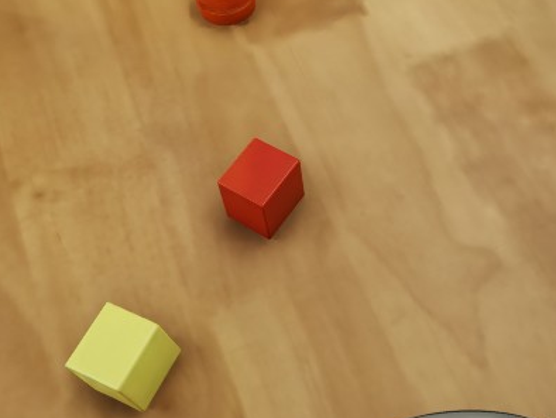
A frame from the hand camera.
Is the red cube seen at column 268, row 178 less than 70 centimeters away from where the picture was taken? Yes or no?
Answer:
yes
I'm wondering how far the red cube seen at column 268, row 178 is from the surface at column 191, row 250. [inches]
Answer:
roughly 2.3 inches
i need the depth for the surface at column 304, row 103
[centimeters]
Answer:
About 41.5 centimeters from the camera.
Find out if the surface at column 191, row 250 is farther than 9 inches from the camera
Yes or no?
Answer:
yes
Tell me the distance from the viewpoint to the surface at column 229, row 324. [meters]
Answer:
0.348 meters.
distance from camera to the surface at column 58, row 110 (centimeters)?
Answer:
It's 42.8 centimeters away.
